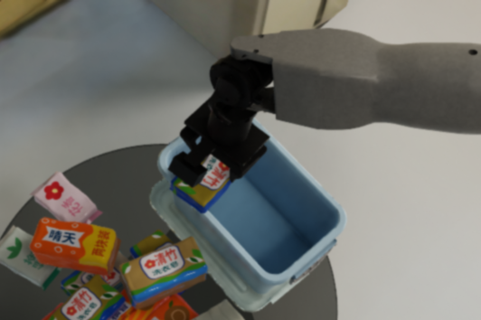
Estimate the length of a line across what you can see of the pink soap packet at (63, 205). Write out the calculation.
Physical size: about 6.1 cm
Opposite edges: (55, 216), (78, 189)
Size in the image = sqrt((78 - 55)^2 + (216 - 189)^2) = 35 px
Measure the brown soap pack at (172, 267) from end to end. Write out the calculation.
Physical size: about 13.6 cm
Opposite edges: (124, 289), (202, 255)
Size in the image = sqrt((202 - 124)^2 + (289 - 255)^2) = 85 px
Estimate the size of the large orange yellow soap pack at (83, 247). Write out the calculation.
Physical size: about 13.2 cm
Opposite edges: (33, 237), (117, 254)
Size in the image = sqrt((117 - 33)^2 + (254 - 237)^2) = 86 px
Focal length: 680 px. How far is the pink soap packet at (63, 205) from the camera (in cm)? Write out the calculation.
Distance = focal length * physical size / size in the image = 680 * 6.1 / 35 = 118.5 cm
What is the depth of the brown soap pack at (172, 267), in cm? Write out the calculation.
Distance = focal length * physical size / size in the image = 680 * 13.6 / 85 = 108.8 cm
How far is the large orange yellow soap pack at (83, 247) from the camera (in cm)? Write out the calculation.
Distance = focal length * physical size / size in the image = 680 * 13.2 / 86 = 104.4 cm
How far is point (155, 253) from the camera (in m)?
1.080
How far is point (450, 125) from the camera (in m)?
0.783
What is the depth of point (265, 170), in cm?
118.7
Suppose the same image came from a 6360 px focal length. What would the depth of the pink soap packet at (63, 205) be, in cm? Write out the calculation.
Distance = focal length * physical size / size in the image = 6360 * 6.1 / 35 = 1108.5 cm
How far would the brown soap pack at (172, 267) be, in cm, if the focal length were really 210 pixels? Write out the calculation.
Distance = focal length * physical size / size in the image = 210 * 13.6 / 85 = 33.6 cm
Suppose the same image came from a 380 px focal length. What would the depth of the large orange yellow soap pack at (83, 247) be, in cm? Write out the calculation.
Distance = focal length * physical size / size in the image = 380 * 13.2 / 86 = 58.3 cm
